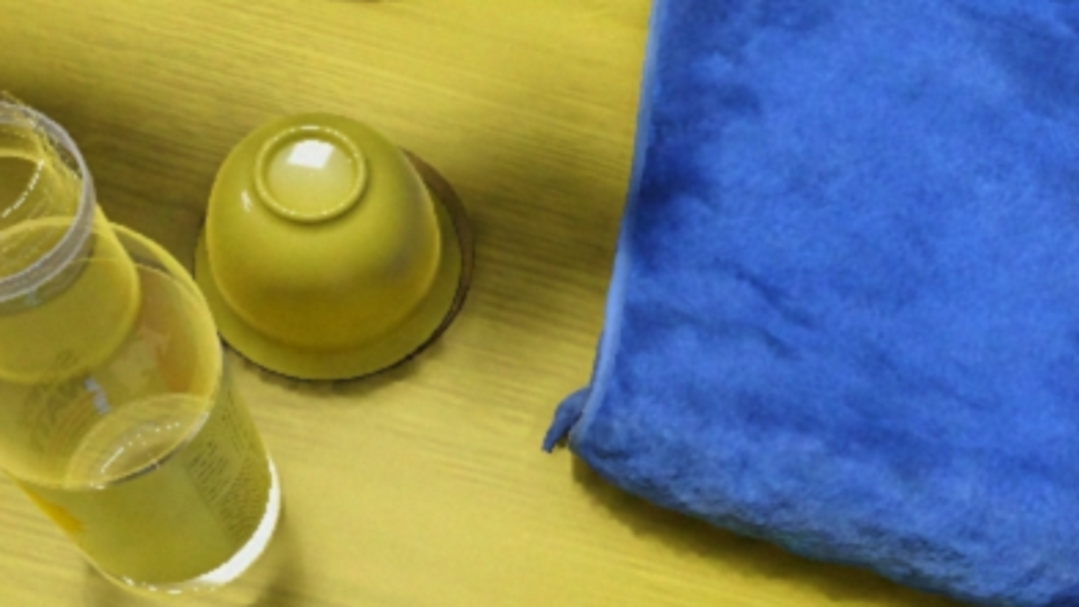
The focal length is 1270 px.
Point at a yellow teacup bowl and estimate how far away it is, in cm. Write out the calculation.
Position in the image: (355, 298)
Edges: (289, 378), (373, 127)
Size in pixels = √((373 − 289)² + (378 − 127)²) = 265 px
Actual size ≈ 8.5 cm
Distance = focal length × actual size ÷ size in pixels = 1270 × 8.5 ÷ 265 = 40.7 cm
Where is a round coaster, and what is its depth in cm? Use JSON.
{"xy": [465, 223], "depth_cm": 44.3}
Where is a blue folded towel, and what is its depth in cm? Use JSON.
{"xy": [976, 67], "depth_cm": 44.3}
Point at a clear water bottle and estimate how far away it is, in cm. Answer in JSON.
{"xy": [31, 372], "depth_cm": 26.3}
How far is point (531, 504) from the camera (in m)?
0.415
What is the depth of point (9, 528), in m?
0.398
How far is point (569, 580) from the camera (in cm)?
40.7
